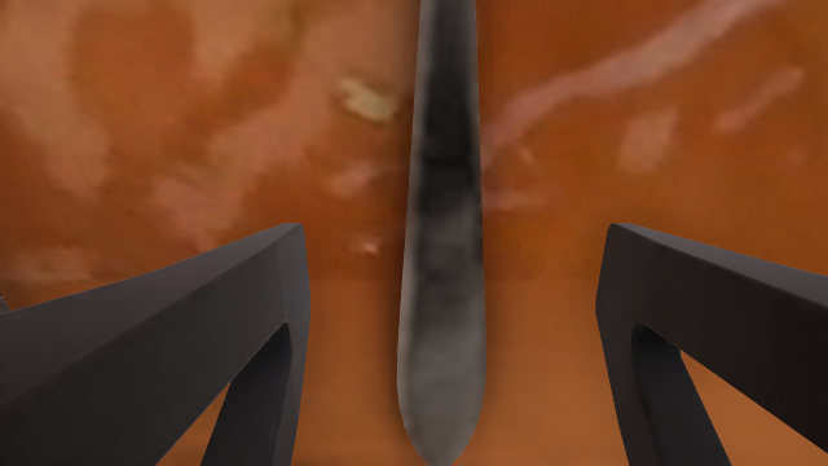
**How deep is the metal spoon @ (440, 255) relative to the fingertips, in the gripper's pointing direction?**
0.4 inches

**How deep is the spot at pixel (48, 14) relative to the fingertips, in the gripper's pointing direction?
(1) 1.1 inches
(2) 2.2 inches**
(1)

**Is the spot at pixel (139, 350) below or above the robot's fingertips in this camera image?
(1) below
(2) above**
(1)

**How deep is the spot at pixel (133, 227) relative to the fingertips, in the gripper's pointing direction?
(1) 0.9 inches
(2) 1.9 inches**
(1)

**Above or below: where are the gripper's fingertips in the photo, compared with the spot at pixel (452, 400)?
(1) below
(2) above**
(2)

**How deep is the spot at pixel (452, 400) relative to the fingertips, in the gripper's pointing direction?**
0.4 inches

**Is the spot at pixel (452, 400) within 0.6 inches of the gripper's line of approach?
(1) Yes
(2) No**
(2)

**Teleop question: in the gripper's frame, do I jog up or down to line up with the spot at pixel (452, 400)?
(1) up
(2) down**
(2)

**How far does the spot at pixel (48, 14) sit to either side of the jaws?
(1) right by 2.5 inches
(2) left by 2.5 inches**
(2)

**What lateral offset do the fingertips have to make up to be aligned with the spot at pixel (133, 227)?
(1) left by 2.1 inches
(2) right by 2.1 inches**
(1)

